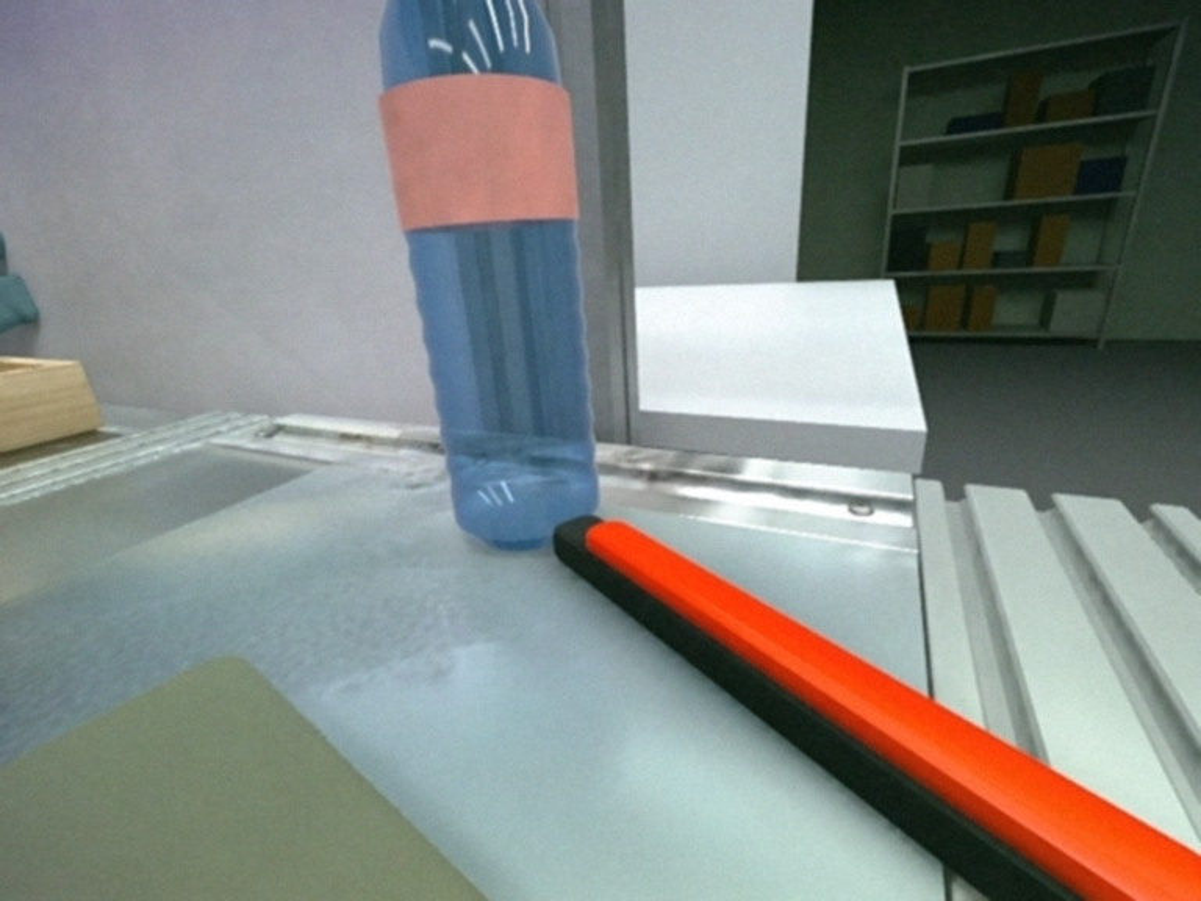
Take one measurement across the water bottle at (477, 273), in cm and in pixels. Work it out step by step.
Real span ≈ 5.5 cm
Edges: (412, 279), (580, 265)
Span in pixels = sqrt((580 - 412)^2 + (279 - 265)^2) = 169 px
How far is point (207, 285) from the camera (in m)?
0.459
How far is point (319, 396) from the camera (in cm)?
44.4
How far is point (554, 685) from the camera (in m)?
0.141
